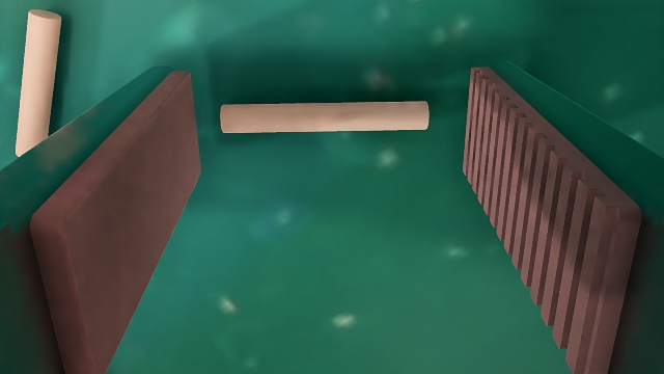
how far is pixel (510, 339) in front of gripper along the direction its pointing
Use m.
Looks like 0.005 m.
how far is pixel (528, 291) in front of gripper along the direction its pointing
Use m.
Looks like 0.005 m.
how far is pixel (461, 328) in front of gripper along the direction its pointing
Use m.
Looks like 0.005 m.
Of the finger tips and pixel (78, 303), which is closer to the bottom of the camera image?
Pixel (78, 303) is nearer the bottom of the camera image than the finger tips.
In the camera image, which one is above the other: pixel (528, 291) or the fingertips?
The fingertips appear above pixel (528, 291) in the camera image.
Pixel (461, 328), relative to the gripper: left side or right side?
The answer is right.
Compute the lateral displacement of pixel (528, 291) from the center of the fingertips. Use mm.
About 43 mm to the right.
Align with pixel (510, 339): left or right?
Looks like right.
